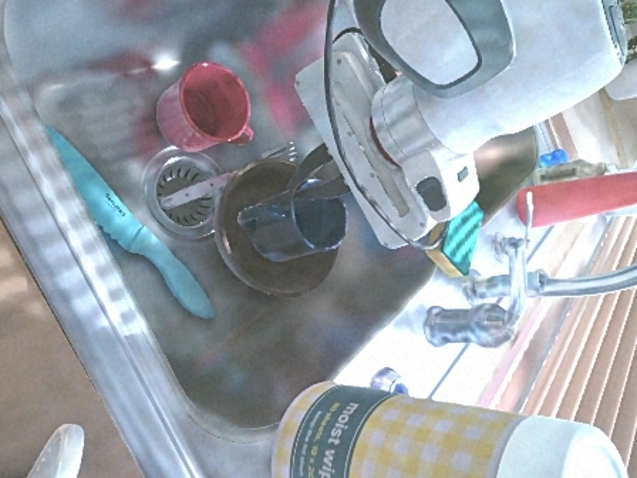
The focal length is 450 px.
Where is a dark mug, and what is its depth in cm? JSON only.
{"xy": [296, 234], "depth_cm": 49.8}
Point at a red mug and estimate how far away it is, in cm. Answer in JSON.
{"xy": [188, 121], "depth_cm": 48.0}
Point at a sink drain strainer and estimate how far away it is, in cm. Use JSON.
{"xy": [152, 201], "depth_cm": 51.9}
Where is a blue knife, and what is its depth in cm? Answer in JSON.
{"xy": [135, 234], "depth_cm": 48.3}
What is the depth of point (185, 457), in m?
0.300
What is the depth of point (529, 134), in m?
0.796
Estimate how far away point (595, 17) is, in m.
0.257
